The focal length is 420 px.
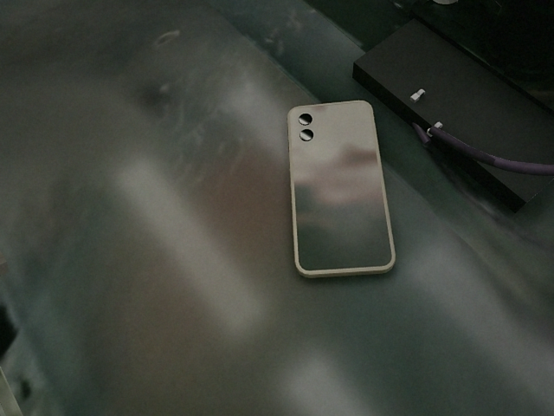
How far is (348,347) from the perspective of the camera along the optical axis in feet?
0.967

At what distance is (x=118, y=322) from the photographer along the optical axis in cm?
32.0

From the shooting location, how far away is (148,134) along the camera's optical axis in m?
0.388

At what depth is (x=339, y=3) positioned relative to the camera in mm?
428

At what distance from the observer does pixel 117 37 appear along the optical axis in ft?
1.455

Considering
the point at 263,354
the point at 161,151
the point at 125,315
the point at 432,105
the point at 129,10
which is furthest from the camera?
the point at 129,10

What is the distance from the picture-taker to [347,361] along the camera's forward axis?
0.291m

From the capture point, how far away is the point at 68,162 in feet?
1.264

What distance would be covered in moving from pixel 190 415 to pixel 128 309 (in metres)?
0.091

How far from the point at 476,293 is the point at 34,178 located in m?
0.381

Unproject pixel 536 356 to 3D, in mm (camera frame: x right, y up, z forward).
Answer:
(172, -98, 280)

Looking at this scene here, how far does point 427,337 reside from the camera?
292 millimetres

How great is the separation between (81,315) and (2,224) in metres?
0.119

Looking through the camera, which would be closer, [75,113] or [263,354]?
[263,354]

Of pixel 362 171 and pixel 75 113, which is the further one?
pixel 75 113

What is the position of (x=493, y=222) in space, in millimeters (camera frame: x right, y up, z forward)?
(164, -11, 320)

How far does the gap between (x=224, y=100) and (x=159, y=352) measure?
0.743 ft
